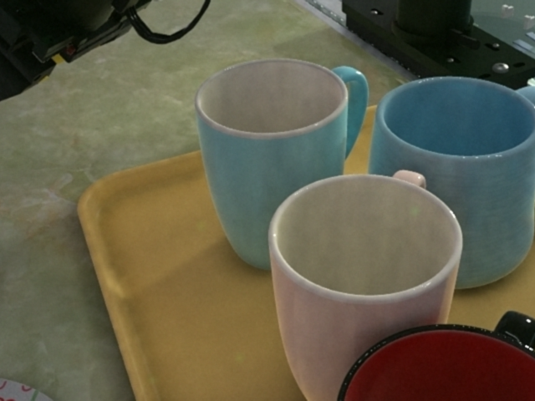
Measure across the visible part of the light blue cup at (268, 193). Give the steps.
Physical size ≈ 12.3 cm
Endpoints: (258, 268), (287, 58)
Apparent size = √((287 − 258)² + (268 − 58)²) = 212 px
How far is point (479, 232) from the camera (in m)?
0.39
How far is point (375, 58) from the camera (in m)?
0.66
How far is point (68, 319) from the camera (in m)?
0.42
